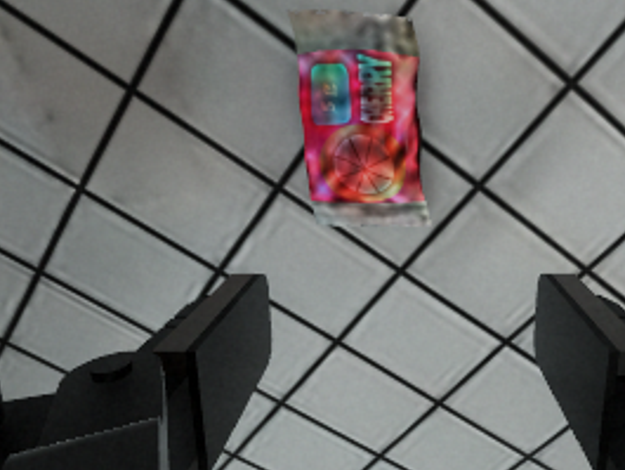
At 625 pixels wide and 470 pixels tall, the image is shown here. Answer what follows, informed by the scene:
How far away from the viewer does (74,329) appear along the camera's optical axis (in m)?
0.195

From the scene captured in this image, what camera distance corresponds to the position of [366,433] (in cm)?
19.4

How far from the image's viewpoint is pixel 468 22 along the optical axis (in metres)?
0.116

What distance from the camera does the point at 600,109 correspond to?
0.118 meters

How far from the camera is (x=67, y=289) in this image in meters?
0.186

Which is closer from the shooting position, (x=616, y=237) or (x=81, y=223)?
(x=616, y=237)

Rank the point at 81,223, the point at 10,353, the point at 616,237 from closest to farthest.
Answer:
the point at 616,237, the point at 81,223, the point at 10,353

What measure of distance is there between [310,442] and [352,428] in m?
0.020

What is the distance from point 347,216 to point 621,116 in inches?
3.33

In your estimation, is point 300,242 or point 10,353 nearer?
point 300,242

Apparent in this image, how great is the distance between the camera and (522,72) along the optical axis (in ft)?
0.390

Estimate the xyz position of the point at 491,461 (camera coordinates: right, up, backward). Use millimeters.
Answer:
(77, -93, -190)

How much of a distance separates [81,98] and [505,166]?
12.3 cm

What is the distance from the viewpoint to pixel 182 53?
0.451ft

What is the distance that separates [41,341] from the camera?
0.200 m

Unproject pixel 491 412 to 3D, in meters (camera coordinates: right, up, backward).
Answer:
(0.072, -0.068, -0.177)

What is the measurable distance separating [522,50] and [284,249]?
0.307ft
